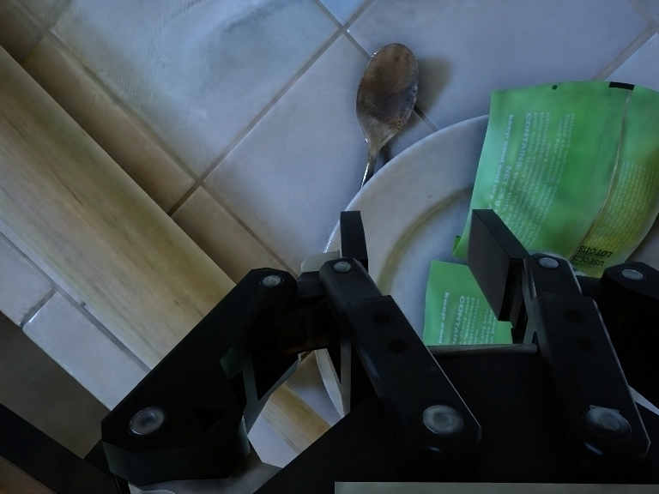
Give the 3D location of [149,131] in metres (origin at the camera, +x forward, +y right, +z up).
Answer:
(0.261, -0.098, 0.063)

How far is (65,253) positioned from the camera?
0.21 meters

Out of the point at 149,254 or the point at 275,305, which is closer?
the point at 275,305

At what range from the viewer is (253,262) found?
0.890ft

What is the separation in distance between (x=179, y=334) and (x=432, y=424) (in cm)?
16.9

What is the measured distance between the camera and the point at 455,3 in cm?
24.2

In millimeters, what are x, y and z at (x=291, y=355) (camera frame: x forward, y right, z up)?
(125, -10, -28)

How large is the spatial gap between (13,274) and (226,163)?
142mm

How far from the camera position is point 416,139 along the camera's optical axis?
255 mm

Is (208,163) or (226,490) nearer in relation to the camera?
(226,490)

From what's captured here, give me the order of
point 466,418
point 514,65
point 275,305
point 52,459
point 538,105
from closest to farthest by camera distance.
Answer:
point 466,418
point 275,305
point 538,105
point 514,65
point 52,459

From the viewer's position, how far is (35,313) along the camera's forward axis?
0.924 ft

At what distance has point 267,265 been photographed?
27.1 centimetres

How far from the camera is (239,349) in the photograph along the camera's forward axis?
0.330 feet

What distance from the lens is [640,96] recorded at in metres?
0.21

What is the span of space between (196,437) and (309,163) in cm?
19.8

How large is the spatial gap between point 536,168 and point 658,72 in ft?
0.32

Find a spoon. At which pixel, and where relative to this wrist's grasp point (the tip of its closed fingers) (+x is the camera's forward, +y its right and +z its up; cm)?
(398, 91), offset (7.4, 0.5, 7.5)
